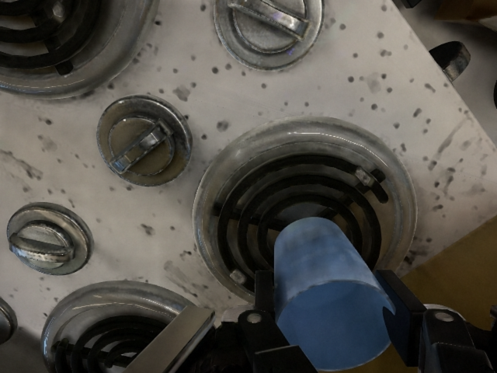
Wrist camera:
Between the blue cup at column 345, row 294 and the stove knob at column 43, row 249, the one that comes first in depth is the blue cup.
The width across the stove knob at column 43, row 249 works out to 3.5cm.
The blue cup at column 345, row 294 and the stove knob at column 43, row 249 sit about 17.7cm from each other.
